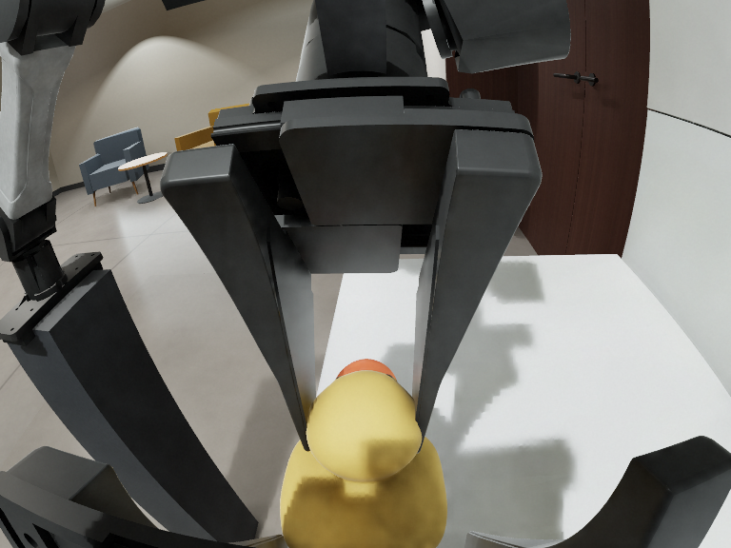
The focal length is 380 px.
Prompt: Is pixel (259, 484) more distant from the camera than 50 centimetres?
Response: yep

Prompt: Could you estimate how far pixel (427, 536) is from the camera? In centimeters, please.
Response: 11.4 centimetres

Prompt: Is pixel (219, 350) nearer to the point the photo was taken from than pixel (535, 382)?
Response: nope

